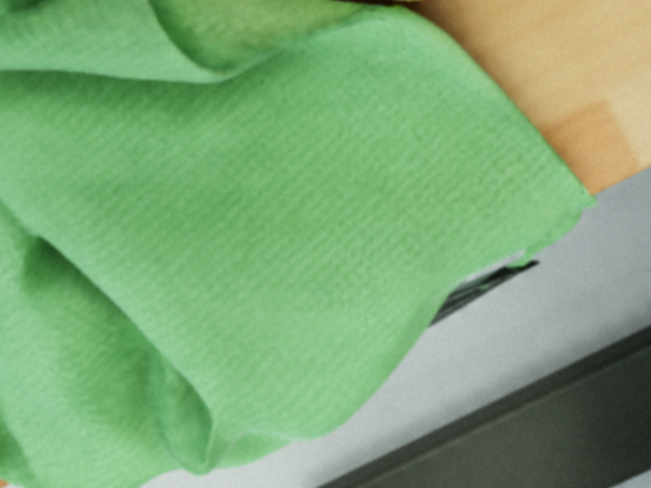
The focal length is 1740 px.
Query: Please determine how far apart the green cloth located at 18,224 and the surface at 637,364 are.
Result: 67 cm
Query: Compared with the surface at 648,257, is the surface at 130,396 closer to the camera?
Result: yes
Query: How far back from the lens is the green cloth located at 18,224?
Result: 30 cm
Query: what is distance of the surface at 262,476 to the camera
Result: 102 cm
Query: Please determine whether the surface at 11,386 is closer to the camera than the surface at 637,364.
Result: yes
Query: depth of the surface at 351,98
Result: 30 cm
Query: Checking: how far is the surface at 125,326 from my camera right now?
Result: 31 cm
